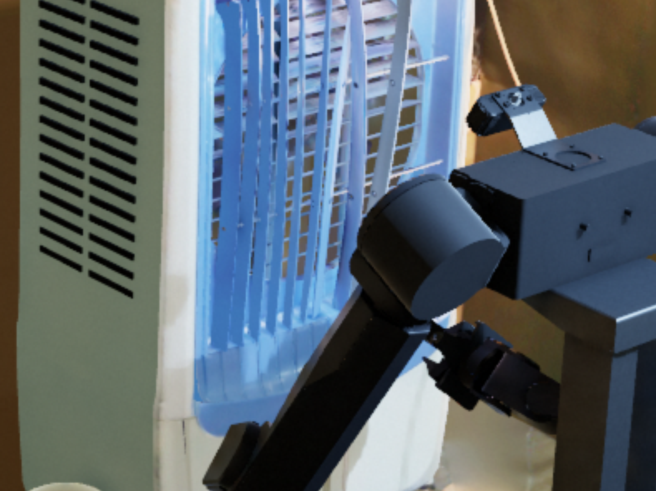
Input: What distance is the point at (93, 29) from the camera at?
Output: 3.13 m
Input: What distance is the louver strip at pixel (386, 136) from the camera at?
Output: 3.27 m
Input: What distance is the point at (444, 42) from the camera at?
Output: 3.37 m
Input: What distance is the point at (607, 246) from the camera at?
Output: 2.76 m
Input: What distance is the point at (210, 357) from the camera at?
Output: 3.22 m
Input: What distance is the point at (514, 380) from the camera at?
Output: 3.14 m
